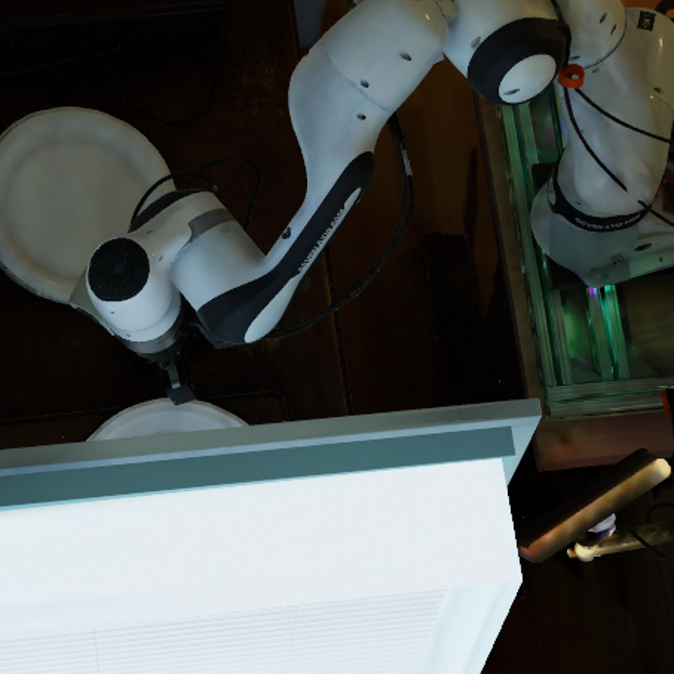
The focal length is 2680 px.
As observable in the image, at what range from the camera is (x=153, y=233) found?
284.7cm

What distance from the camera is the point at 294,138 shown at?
347.2 cm

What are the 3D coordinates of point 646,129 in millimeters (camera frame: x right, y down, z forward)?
(351, -235, 3028)

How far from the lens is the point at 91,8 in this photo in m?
3.381

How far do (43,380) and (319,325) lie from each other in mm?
354

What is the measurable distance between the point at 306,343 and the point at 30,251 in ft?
1.194

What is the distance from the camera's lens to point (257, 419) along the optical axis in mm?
3207

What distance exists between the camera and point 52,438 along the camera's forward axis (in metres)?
3.180

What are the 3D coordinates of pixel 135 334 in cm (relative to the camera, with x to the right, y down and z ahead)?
(-22.0, -0.2, 292.4)

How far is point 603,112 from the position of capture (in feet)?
9.490

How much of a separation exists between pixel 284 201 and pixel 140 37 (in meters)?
0.285

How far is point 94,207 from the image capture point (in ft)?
11.084

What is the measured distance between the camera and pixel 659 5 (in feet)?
11.664

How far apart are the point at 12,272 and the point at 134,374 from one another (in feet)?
0.651

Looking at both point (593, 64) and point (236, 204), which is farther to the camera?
point (236, 204)

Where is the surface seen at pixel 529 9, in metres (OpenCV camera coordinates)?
(0.202, -0.343, 2.802)

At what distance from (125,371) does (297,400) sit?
0.714ft

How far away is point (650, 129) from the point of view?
3.032 m

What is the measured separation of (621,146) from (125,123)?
70.6cm
